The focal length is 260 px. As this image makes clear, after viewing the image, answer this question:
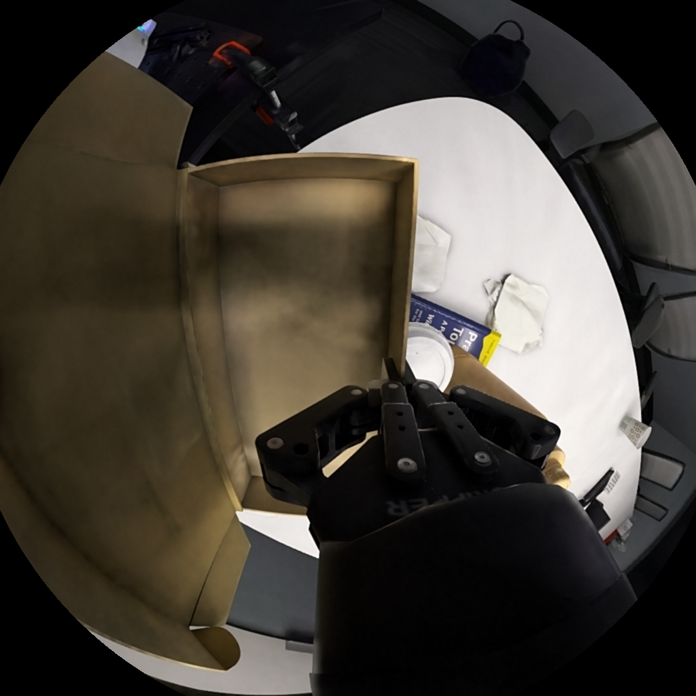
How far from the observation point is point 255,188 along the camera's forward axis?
144mm

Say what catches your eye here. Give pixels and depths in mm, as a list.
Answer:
- backpack [484,81]: 638 mm
- white crumpled napkin [511,298]: 380 mm

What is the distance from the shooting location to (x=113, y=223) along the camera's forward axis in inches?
2.74

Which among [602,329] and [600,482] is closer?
[602,329]

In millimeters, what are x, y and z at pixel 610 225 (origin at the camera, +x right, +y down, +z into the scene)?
(897, -417, 513)

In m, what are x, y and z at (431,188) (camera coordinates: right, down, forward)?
(0.124, -0.238, 0.332)

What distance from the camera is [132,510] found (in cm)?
7.8

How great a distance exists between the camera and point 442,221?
350mm

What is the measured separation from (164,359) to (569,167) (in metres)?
1.013

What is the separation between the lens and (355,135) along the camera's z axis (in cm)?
30.2

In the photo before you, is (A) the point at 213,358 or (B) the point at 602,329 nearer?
(A) the point at 213,358

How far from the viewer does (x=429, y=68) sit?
0.726m

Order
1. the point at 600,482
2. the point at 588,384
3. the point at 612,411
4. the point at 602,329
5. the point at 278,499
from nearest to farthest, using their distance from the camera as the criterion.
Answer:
the point at 278,499 → the point at 602,329 → the point at 588,384 → the point at 612,411 → the point at 600,482

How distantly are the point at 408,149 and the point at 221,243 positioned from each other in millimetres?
326

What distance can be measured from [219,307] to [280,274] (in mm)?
49

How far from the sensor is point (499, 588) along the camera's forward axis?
22 millimetres

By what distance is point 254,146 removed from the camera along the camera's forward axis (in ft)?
2.854

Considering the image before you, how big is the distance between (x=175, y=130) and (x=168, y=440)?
16.3cm
